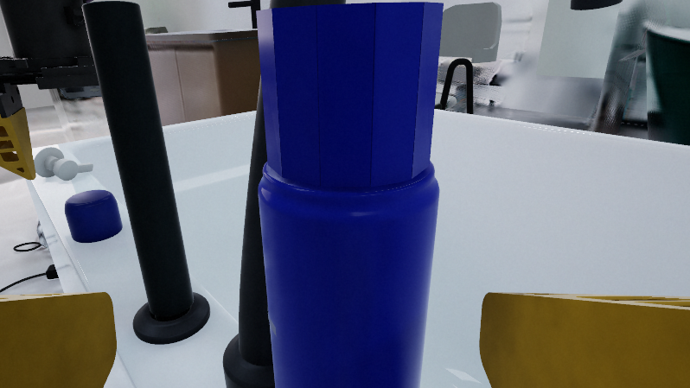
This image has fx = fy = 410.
<question>hey which is further back, point [309, 44] or the grey chair at [482, 25]</question>
<answer>The grey chair at [482, 25].</answer>
<question>closer one? point [292, 316] / point [550, 130]</question>
<answer>Point [292, 316].</answer>
<question>Are the camera and the blue bottle at [373, 269] separated by more than 0.06 metres? (yes/no)</question>
<answer>Yes.</answer>
<question>distance camera point [483, 292]
Roughly is fine.</question>
<answer>0.81 metres.</answer>
<question>Tell me whether point [673, 222] is closer to the camera than point [419, 181]. (yes/no)</question>
<answer>No.</answer>
<question>What depth does the camera see point [53, 8] at? Roughly is fine.</question>
<answer>0.28 metres.</answer>
